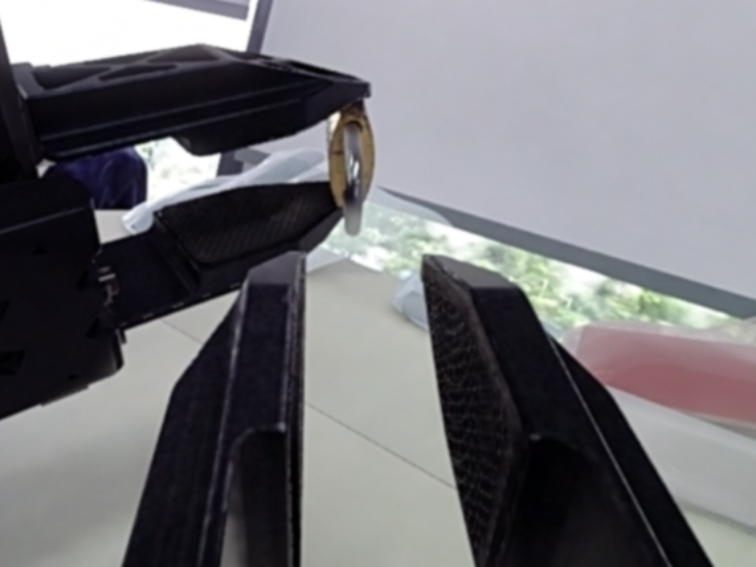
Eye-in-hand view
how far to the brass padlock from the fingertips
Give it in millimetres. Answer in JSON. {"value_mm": 35}
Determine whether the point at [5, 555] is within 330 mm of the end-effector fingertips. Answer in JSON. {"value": true}
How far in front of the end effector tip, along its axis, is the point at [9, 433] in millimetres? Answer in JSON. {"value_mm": 84}
